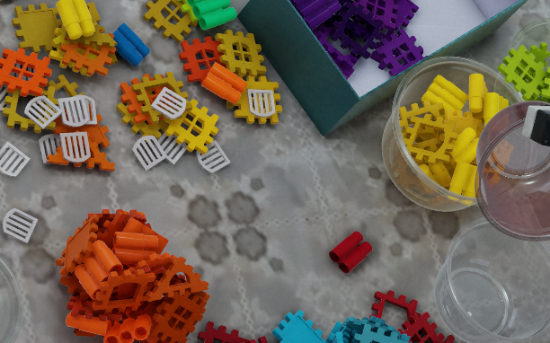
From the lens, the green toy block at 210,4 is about 2.28 m away.
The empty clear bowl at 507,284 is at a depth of 2.31 m.
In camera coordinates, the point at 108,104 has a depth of 2.22 m.
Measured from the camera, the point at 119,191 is 2.18 m away.
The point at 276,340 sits 2.18 m from the camera.
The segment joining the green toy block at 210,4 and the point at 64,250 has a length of 0.35 m.
